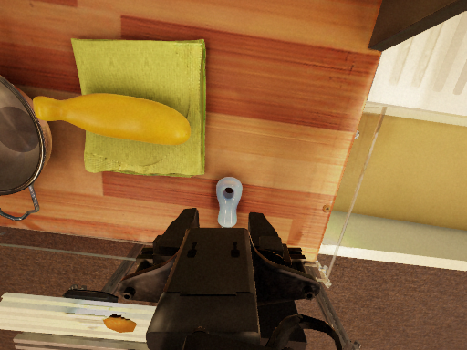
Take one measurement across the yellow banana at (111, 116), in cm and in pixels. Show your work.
Physical size ≈ 2.9 cm
Opposite edges: (108, 136), (115, 93)
Size in the image = √((115 - 108)² + (136 - 93)²) = 44 px
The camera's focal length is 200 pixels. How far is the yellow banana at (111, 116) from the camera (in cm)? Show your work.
Distance from the camera = focal length × physical size / size in the image = 200 × 2.9 / 44 = 13.2 cm
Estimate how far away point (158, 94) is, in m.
0.16
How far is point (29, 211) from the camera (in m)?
0.16
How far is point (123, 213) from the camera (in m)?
0.20
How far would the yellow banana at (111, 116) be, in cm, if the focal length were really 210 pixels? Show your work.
Distance from the camera = focal length × physical size / size in the image = 210 × 2.9 / 44 = 13.8 cm
